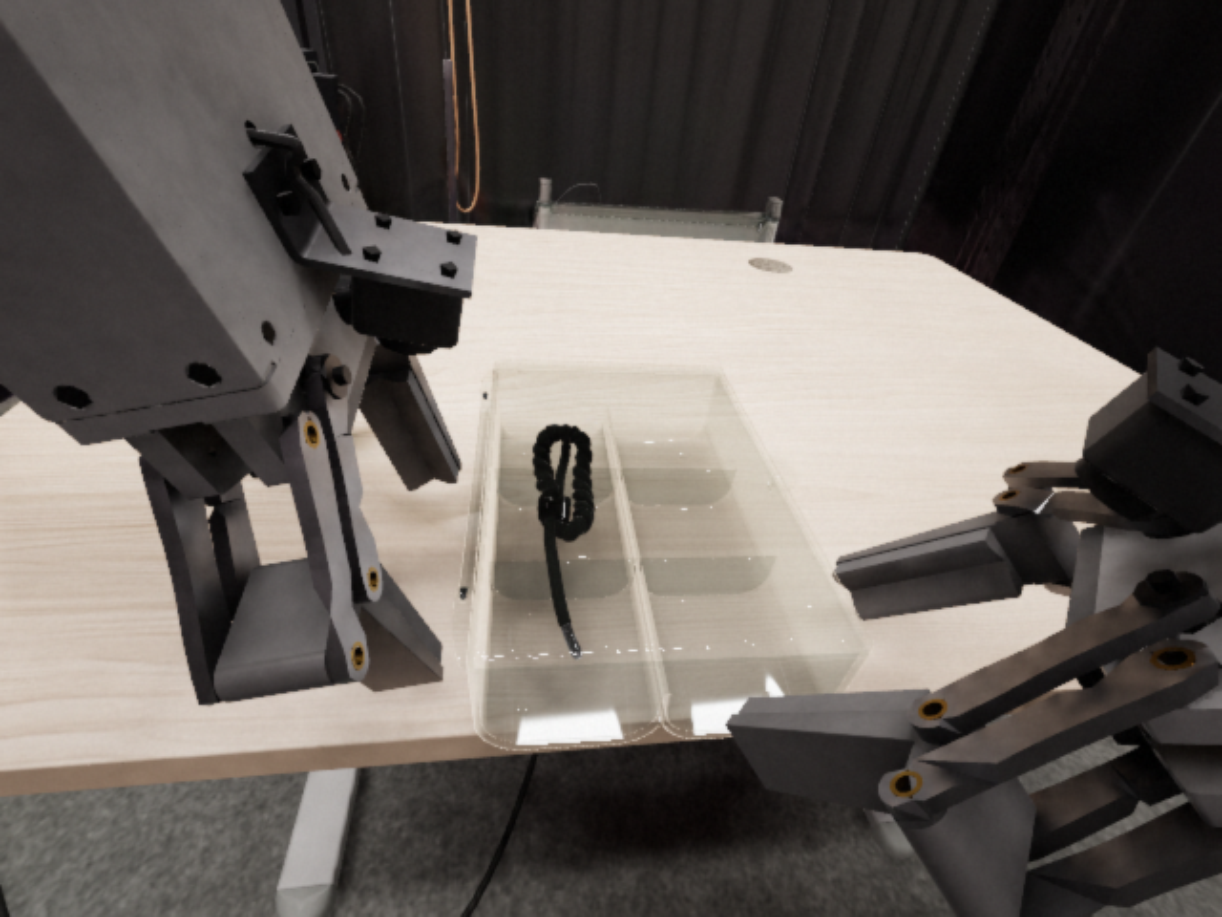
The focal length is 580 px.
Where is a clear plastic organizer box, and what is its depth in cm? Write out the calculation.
Position in the image: (732, 593)
Edges: (462, 554), (824, 554)
Span in pixels = 824 − 462 = 362 px
Physical span ≈ 12.6 cm
Distance = focal length × physical span / span in pixels = 580 × 12.6 / 362 = 20.2 cm
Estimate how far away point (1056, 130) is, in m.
1.290
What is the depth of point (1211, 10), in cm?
122.0
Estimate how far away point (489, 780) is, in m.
0.778
